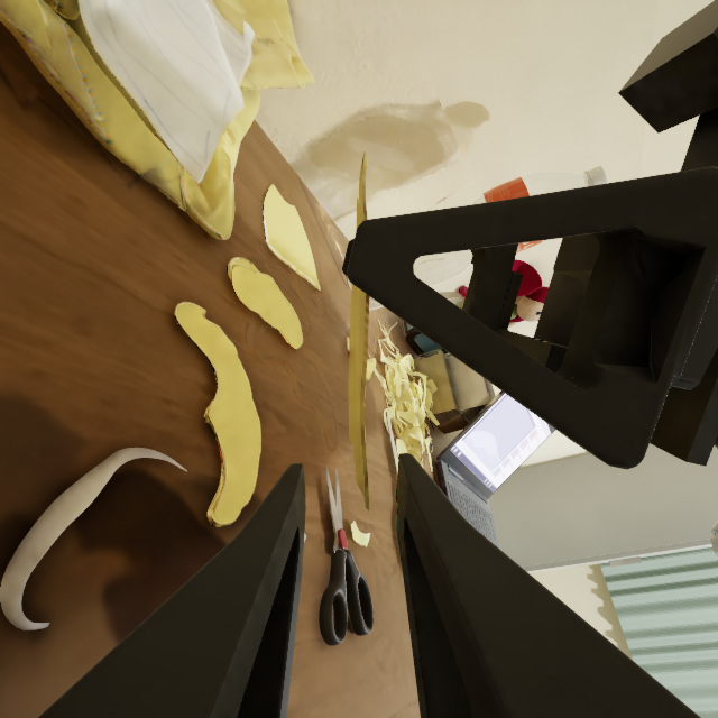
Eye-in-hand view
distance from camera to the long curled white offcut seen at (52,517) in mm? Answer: 173 mm
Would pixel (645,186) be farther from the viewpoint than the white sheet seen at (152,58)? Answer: No
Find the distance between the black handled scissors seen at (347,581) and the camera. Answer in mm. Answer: 358 mm
